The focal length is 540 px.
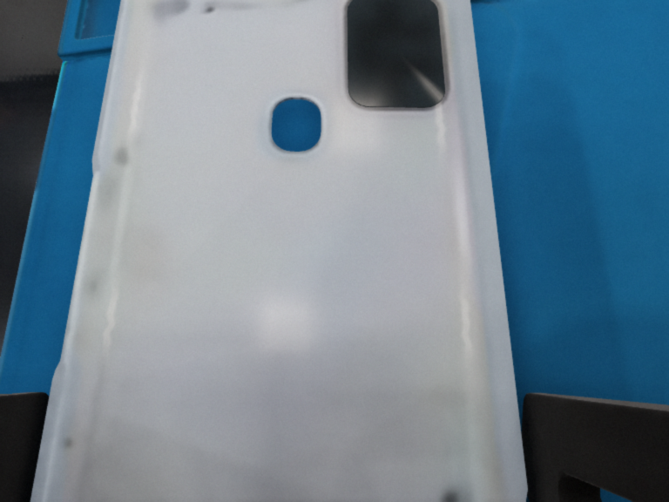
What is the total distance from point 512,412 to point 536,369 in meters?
0.037

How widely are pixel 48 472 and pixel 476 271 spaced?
76 mm

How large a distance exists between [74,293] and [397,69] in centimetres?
7.5

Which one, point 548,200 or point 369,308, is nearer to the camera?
point 369,308

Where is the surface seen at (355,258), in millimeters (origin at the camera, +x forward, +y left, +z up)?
(96, -4, -1)

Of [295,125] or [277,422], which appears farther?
[295,125]

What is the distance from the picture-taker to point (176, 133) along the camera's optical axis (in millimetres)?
104

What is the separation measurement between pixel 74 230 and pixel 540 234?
124 mm

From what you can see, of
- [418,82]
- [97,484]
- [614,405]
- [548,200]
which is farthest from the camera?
[548,200]

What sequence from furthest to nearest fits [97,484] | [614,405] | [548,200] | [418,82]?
[548,200]
[418,82]
[97,484]
[614,405]

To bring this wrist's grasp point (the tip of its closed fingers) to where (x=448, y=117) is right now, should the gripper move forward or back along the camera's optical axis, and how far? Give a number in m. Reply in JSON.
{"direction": "forward", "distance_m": 0.018}

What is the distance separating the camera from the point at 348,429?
85 millimetres

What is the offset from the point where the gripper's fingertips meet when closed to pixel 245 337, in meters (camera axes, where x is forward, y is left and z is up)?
(0.002, 0.007, 0.015)

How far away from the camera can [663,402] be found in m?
0.111

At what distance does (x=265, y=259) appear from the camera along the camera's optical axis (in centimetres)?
9.5

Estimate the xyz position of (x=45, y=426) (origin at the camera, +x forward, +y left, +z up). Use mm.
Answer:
(82, 44, -27)

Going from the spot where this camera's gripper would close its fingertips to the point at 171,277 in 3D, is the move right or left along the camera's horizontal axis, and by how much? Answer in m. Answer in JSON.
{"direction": "left", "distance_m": 0.021}

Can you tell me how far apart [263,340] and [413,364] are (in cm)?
2.5

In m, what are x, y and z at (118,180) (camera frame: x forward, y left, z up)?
(0.099, 0.040, 0.013)

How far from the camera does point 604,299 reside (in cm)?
12.0

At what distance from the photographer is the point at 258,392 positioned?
0.286 feet

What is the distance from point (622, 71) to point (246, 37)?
0.097 metres

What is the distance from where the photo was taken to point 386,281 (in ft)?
0.309

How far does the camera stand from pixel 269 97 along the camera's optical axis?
0.352 ft

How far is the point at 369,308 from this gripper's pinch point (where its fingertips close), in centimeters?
2.5

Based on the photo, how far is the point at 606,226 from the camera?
12.6 centimetres

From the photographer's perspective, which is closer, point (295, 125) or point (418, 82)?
point (418, 82)
